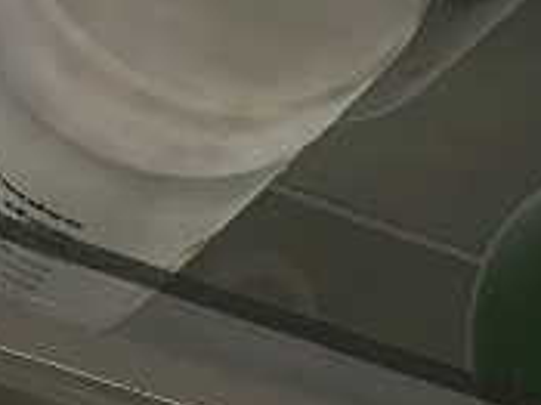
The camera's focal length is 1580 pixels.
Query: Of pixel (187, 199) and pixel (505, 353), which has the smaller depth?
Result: Pixel (187, 199).
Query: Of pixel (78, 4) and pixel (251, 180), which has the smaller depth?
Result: Pixel (78, 4).
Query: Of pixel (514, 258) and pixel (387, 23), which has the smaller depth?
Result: Pixel (387, 23).
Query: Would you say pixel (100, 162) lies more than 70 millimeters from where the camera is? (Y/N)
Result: Y.
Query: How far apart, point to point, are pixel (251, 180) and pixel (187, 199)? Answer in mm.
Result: 8 millimeters.
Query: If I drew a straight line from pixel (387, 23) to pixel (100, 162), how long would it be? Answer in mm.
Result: 33 millimeters.
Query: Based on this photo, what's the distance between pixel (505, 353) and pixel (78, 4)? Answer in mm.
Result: 105 millimeters.
